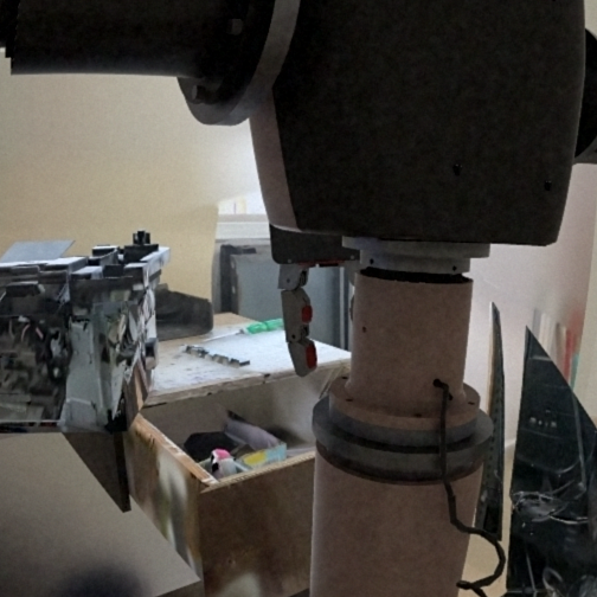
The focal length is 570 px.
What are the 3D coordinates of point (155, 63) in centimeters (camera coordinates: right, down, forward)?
(-8.6, -14.6, 32.3)

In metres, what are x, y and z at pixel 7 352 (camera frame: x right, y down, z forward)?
(-0.328, 0.051, 0.583)

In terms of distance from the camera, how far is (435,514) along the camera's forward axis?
1.418ft

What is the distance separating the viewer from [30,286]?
1.845 ft

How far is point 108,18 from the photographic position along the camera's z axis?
0.918 ft

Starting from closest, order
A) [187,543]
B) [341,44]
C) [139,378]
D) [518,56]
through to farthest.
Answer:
[341,44], [518,56], [187,543], [139,378]

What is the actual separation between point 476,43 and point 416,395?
0.269 meters

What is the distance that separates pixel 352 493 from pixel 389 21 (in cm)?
35.3

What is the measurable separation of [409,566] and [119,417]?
36.2 cm

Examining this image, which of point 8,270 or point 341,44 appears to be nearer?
point 341,44

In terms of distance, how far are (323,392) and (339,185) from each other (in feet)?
2.294

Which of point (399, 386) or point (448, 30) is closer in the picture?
point (448, 30)

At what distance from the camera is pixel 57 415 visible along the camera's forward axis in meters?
0.605

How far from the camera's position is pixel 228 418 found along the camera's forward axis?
3.009 ft

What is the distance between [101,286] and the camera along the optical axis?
0.569 metres

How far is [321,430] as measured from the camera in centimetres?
46.4

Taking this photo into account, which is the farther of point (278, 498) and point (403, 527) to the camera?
point (278, 498)

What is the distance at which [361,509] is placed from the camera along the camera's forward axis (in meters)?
0.441

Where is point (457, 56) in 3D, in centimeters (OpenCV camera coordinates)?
(10.1, -16.1, 34.1)

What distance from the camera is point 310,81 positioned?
34.6 centimetres

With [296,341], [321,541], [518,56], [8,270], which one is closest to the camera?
[518,56]

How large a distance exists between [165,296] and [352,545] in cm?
86.2

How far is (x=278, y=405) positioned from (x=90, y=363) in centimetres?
55.4
